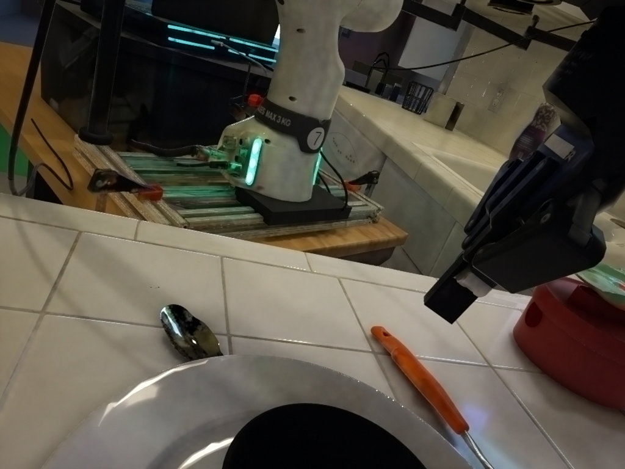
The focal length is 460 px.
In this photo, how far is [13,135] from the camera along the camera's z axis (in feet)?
0.939

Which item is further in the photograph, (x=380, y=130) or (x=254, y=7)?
(x=380, y=130)

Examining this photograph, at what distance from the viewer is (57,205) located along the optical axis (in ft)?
1.256

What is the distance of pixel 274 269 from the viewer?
1.344ft

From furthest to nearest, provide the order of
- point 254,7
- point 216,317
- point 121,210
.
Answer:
point 254,7, point 121,210, point 216,317

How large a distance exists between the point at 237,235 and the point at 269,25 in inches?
24.20

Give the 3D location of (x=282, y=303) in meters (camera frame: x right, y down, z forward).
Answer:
(-0.024, 0.055, 0.365)

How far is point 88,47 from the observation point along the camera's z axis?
78.7 centimetres

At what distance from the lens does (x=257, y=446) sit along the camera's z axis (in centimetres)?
19.9

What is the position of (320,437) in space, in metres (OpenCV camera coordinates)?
(0.004, 0.095, 0.216)

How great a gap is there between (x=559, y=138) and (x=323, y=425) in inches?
7.37

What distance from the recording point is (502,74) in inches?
74.10

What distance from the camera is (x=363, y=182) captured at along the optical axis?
101.3 cm

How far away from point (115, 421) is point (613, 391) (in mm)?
382

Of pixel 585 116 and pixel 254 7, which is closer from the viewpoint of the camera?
pixel 585 116

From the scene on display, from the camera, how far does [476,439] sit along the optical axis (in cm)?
30.0

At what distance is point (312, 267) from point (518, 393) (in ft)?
0.659
